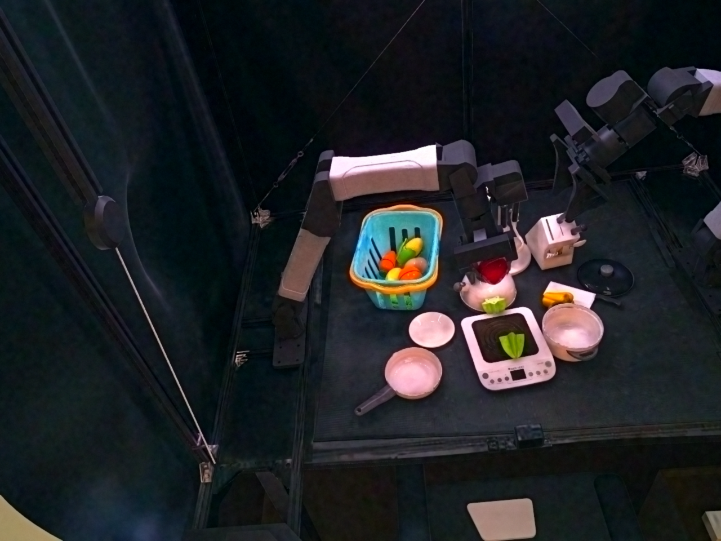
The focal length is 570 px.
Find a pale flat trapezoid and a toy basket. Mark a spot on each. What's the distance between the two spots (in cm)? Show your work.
Pale flat trapezoid: pixel (486, 514), depth ~ 116.6 cm
Toy basket: pixel (397, 215), depth ~ 137.0 cm
Offset in the image plane ~ 65.6 cm
Depth offset = 137.0 - 116.6 = 20.4 cm
Total distance = sqrt(offset in the image plane**2 + depth offset**2) = sqrt(65.6**2 + 20.4**2) = 68.7 cm
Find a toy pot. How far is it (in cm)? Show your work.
Position in the image: (574, 325)
Opposite edges: (562, 359), (579, 304)
Apparent size = sqrt((579 - 562)**2 + (359 - 304)**2) = 58 px
True size ~ 12.3 cm
Depth = focal length * true size / apparent size = 570 * 12.3 / 58 = 120.9 cm
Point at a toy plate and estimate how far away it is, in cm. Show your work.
Position in the image: (438, 323)
Opposite edges: (408, 329), (454, 329)
Apparent size = 454 - 408 = 46 px
True size ~ 9.9 cm
Depth = focal length * true size / apparent size = 570 * 9.9 / 46 = 122.7 cm
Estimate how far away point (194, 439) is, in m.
0.999
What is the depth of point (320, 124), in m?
1.433
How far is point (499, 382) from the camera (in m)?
1.107
